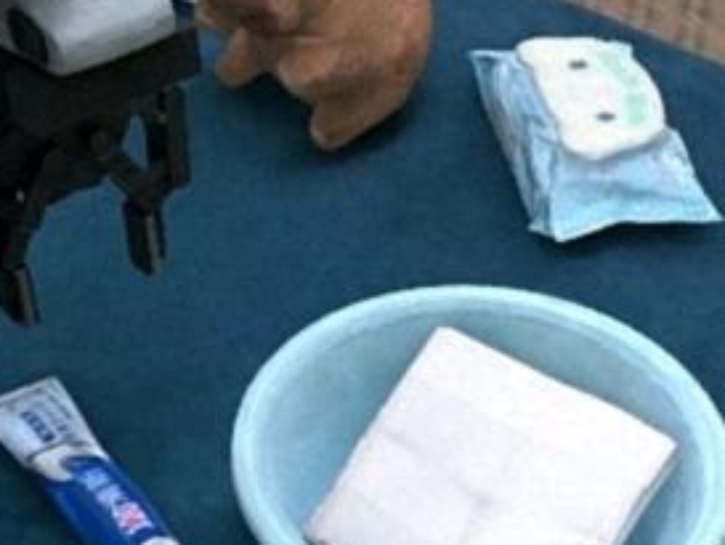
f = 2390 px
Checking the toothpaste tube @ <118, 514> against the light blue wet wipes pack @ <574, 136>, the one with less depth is the toothpaste tube.
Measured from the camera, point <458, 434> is 1.28 m away.
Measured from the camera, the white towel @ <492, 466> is 1.28 m away.
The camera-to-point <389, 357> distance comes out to 1.33 m.
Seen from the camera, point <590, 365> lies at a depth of 1.32 m.
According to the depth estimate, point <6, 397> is 1.36 m from the camera.
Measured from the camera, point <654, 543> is 1.30 m away.
